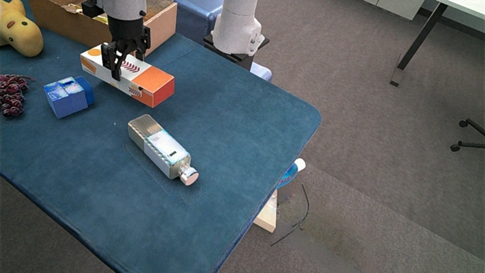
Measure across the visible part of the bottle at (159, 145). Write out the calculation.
Physical size ≈ 7.2 cm
Edges: (148, 156), (170, 135)
Apparent size = √((170 − 148)² + (156 − 135)²) = 30 px
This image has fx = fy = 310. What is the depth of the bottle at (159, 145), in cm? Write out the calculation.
Depth = focal length × physical size ÷ apparent size = 310 × 7.2 ÷ 30 = 74.4 cm
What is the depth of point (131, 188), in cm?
67.1
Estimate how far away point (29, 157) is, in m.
0.671
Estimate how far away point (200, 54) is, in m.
1.062
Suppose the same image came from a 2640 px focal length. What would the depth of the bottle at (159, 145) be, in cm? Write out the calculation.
Depth = focal length × physical size ÷ apparent size = 2640 × 7.2 ÷ 30 = 633.6 cm
